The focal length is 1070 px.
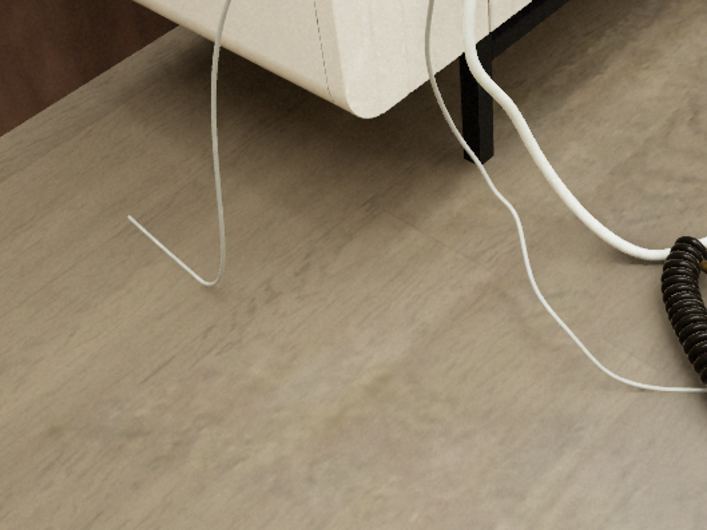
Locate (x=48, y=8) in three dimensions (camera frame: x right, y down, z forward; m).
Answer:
(-0.268, -0.225, 0.943)

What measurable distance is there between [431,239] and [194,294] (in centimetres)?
18.3

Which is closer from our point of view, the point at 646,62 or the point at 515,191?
the point at 515,191

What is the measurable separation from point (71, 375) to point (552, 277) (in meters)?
0.352

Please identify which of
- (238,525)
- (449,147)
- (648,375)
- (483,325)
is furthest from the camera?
(449,147)

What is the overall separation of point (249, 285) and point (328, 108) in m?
0.213

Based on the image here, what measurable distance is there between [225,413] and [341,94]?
0.227 meters

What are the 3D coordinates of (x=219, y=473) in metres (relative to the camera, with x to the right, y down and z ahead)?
(-0.086, 0.135, 0.691)

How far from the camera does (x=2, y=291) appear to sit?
82.9 centimetres

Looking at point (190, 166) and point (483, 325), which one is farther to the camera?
point (190, 166)

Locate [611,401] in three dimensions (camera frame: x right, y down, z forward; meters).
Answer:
(0.168, 0.089, 0.696)

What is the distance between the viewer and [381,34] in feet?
2.234

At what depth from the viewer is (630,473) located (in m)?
0.657

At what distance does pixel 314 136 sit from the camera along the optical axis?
3.007 feet

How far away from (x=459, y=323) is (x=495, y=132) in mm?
210

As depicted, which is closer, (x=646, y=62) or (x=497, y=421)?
(x=497, y=421)

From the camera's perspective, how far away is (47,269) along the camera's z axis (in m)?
0.841

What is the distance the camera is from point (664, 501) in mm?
642

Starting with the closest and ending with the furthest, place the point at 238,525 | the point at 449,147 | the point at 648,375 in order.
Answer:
the point at 238,525
the point at 648,375
the point at 449,147

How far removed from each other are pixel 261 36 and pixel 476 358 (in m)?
0.261

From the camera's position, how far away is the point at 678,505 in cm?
63.9

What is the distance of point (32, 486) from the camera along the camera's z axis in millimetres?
700

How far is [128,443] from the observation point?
71.5 cm
